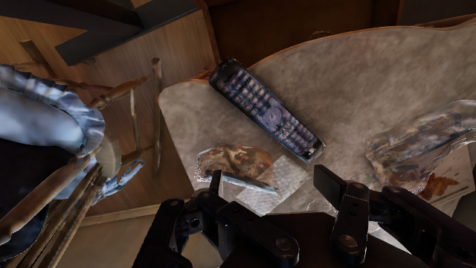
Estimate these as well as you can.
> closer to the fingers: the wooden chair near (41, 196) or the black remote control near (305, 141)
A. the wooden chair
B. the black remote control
B
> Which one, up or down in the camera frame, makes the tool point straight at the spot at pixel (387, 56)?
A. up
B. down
A
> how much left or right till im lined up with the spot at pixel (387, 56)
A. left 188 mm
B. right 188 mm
B
